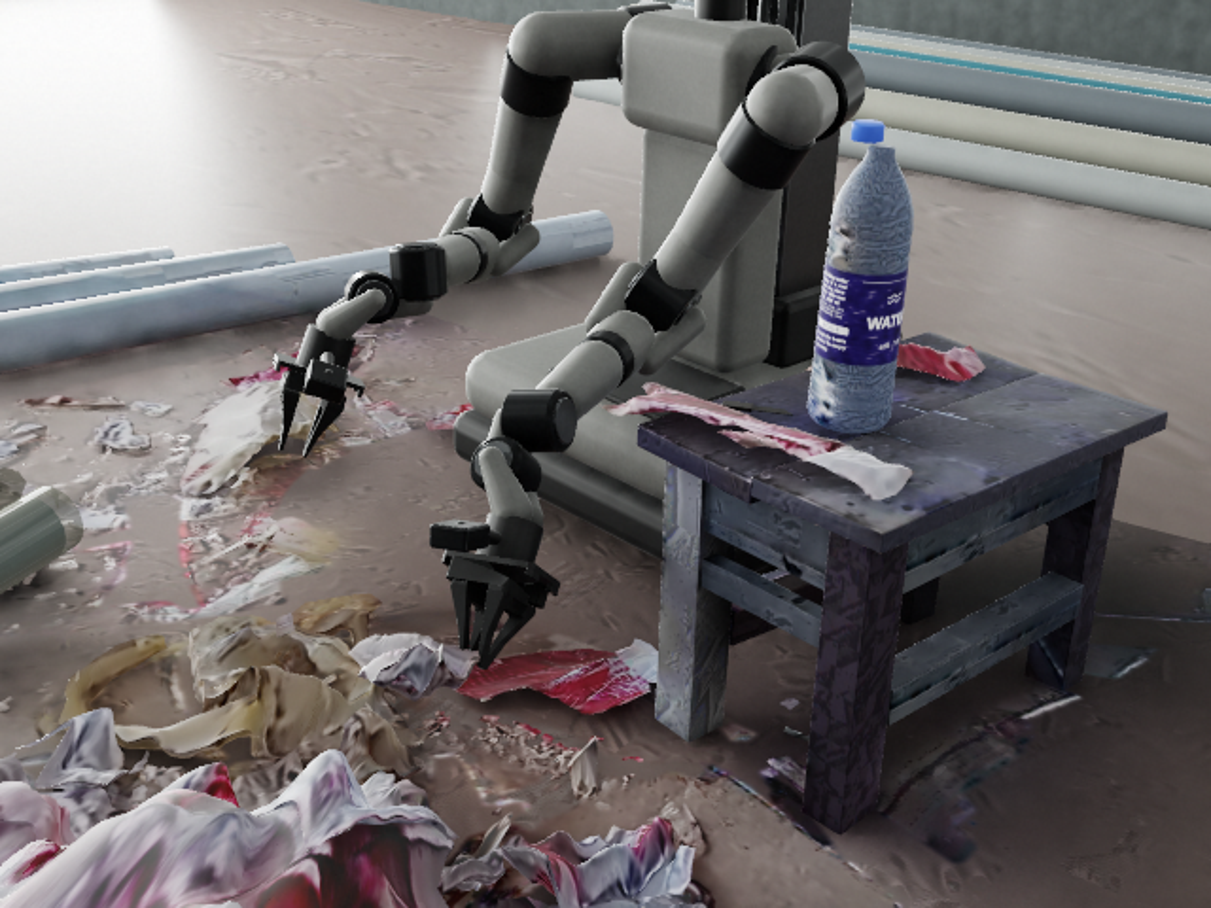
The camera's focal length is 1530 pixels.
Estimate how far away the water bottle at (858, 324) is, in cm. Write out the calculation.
Actual size ≈ 26.5 cm
Endpoints: (845, 432), (882, 143)
Size in pixels = √((882 − 845)² + (432 − 143)²) = 291 px
Depth = focal length × actual size / size in pixels = 1530 × 26.5 / 291 = 139.3 cm
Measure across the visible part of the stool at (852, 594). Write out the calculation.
Actual size ≈ 46.1 cm
Endpoints: (660, 606), (1101, 579)
Size in pixels = √((1101 − 660)² + (606 − 579)²) = 442 px
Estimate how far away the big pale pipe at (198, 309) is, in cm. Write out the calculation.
Actual size ≈ 8.9 cm
Endpoints: (193, 280), (203, 334)
Size in pixels = √((203 − 193)² + (334 − 280)²) = 55 px
Depth = focal length × actual size / size in pixels = 1530 × 8.9 / 55 = 247.6 cm
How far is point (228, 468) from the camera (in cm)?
198.9
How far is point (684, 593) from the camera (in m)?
1.468
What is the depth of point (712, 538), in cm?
144.0
